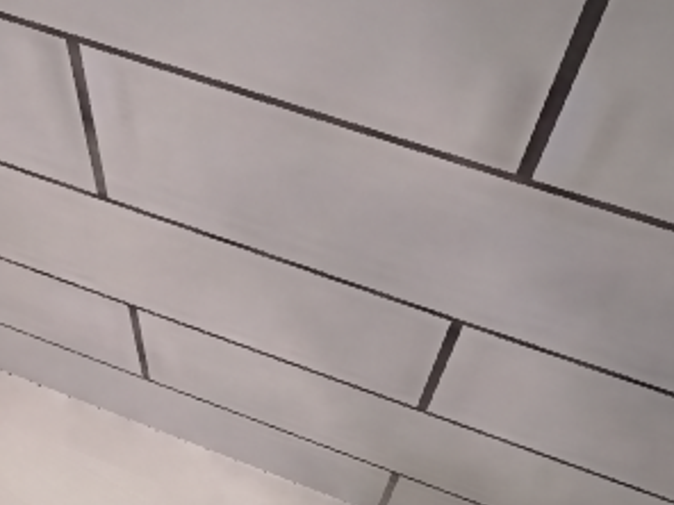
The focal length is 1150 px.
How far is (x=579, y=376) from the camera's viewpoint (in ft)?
0.50

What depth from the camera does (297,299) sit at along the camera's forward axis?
16.1cm

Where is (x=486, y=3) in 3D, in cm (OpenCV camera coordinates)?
(1.2, -2.0, 9.4)

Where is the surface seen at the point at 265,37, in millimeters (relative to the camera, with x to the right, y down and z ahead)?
(-7, -20, 108)

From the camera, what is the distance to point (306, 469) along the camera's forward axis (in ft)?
0.78

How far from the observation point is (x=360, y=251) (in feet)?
0.47

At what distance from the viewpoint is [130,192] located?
14.9 centimetres

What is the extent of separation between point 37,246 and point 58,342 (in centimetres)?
4.7

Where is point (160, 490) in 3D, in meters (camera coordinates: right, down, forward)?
(-0.038, 0.051, 0.248)

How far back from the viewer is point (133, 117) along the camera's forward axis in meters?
0.13

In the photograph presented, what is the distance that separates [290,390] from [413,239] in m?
0.07

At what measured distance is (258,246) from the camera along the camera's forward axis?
0.494ft

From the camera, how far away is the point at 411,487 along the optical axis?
22.3 centimetres

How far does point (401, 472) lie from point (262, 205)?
0.300 feet

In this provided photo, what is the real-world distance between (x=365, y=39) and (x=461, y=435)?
98mm

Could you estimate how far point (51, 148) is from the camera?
146mm

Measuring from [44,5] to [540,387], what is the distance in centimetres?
8.4
